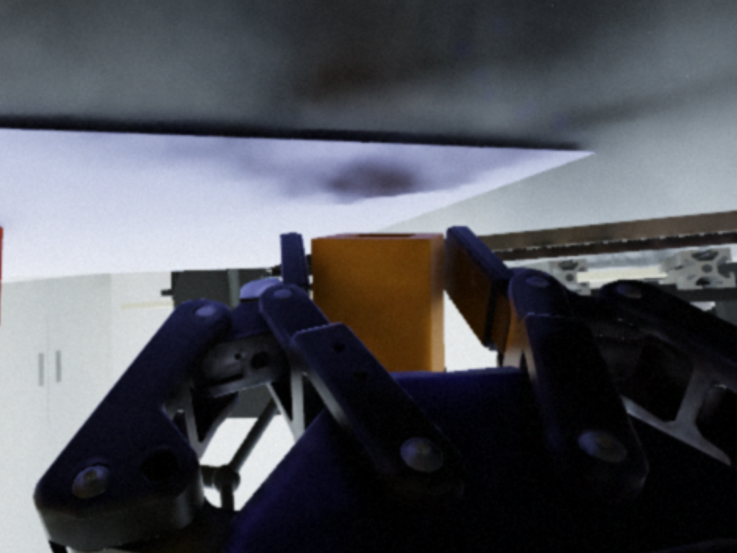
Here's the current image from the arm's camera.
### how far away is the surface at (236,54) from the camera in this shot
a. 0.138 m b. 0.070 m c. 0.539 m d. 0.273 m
b. 0.070 m

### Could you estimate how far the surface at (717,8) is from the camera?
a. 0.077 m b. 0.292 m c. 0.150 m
a. 0.077 m

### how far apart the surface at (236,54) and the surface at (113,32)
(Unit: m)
0.017 m

